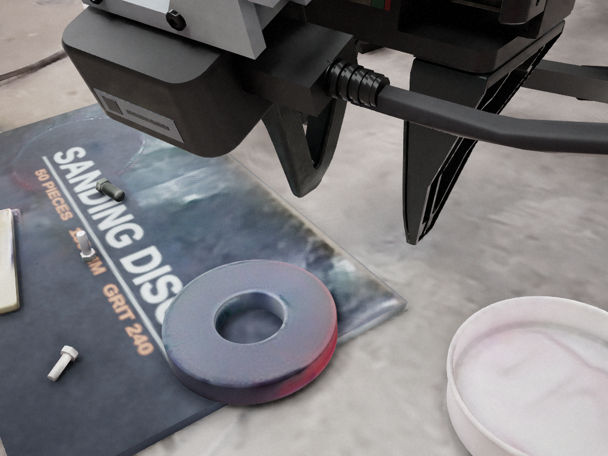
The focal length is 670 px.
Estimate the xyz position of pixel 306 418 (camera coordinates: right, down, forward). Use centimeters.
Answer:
(0.1, 9.7, 34.1)

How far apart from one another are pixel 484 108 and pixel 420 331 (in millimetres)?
190

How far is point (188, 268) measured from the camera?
430 millimetres

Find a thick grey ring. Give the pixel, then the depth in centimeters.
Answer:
(203, 301), 38.5 centimeters

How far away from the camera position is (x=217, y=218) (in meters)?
0.470

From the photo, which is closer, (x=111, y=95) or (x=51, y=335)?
(x=111, y=95)

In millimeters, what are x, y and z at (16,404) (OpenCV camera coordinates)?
(-151, 93, 353)

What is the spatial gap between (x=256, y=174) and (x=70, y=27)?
0.373 meters

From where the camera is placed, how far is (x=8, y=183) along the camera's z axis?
1.716 ft

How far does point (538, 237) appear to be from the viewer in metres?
0.441

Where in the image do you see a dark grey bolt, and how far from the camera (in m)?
(113, 190), 0.490 m

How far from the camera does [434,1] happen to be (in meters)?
0.189

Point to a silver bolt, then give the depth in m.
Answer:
(60, 366), 0.365 m

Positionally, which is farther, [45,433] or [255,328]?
[255,328]

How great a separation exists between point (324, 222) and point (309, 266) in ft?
0.172

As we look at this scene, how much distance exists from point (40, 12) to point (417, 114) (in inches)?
32.88

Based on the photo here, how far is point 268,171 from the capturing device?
0.523 m

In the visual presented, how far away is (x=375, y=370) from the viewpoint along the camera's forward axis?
363 mm

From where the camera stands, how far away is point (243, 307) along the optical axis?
39.5cm

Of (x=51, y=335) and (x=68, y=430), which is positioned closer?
(x=68, y=430)
